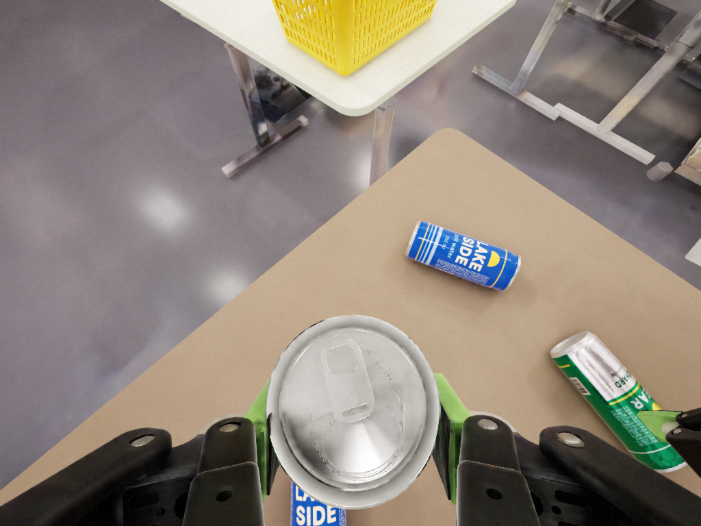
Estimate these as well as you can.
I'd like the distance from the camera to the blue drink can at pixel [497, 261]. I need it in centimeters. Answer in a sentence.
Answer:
From the lens, the blue drink can at pixel [497, 261] is about 37.0 cm away.
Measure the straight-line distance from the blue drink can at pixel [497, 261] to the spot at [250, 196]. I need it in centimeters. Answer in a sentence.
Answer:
The segment joining the blue drink can at pixel [497, 261] and the spot at [250, 196] has a length of 140.4 cm.
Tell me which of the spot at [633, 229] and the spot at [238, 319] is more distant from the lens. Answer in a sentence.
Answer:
When the spot at [633, 229] and the spot at [238, 319] are compared by camera distance, the farther is the spot at [633, 229].
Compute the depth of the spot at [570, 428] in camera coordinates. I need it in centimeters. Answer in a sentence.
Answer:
The photo places the spot at [570, 428] at a depth of 7.7 cm.
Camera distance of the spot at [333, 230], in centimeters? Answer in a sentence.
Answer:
Seen from the camera, the spot at [333, 230] lies at a depth of 44.9 cm.
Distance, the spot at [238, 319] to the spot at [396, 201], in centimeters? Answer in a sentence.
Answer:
The distance of the spot at [238, 319] from the spot at [396, 201] is about 28.3 cm.
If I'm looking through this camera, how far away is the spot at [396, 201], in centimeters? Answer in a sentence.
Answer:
Relative to the camera, the spot at [396, 201] sits at a depth of 46.8 cm.
